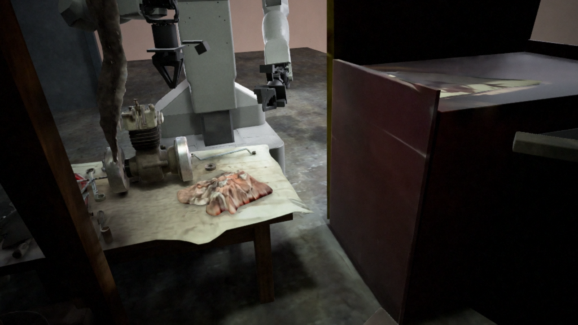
As far as I can tell, the small metal engine near column 139, row 124 is 85.1 cm from the camera.
Between pixel column 309, row 290 and the orange rag near column 218, row 194, the nearer to the camera turns out to be the orange rag near column 218, row 194.
The depth of pixel column 288, row 318 is 92.7 cm.
Pixel column 330, row 73 sits 105.7 cm from the camera.
The 3D distance between pixel column 330, row 73 and pixel column 109, row 101 comes to 65.9 cm.
